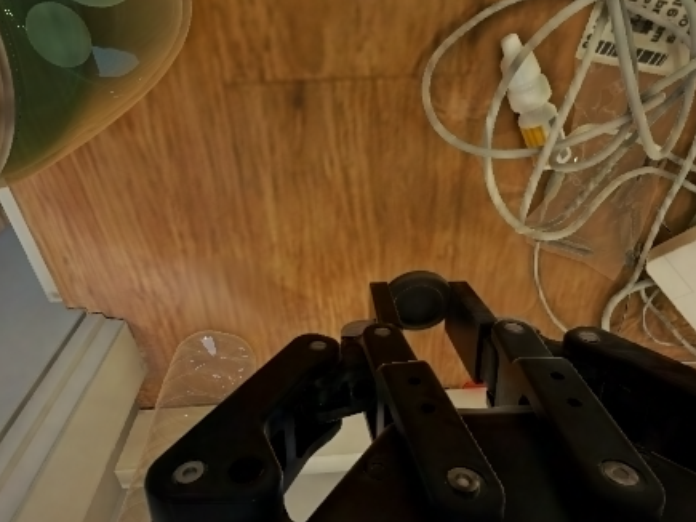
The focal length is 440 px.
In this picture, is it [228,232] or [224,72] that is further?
[228,232]

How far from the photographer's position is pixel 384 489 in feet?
0.253

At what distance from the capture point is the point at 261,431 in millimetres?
88

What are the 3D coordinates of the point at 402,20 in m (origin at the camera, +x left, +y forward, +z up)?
(-0.028, 0.221, 0.123)

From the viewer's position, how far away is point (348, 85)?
0.237 meters

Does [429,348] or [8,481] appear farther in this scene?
[429,348]

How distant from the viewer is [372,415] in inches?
4.95

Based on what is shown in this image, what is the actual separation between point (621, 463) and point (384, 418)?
1.83 inches

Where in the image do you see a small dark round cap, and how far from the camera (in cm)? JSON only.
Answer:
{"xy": [413, 308], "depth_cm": 17.1}

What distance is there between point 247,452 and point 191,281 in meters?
0.239

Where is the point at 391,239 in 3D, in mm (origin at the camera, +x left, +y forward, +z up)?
(-29, 294, 15)

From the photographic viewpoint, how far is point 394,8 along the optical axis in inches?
8.59

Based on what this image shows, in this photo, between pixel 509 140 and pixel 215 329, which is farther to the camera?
pixel 215 329

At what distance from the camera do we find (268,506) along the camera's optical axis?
0.246 feet

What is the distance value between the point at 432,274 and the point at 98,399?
0.236 metres

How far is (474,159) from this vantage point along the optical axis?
265 mm

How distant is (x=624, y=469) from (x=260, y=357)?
0.987ft

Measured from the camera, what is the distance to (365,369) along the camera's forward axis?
0.120 m
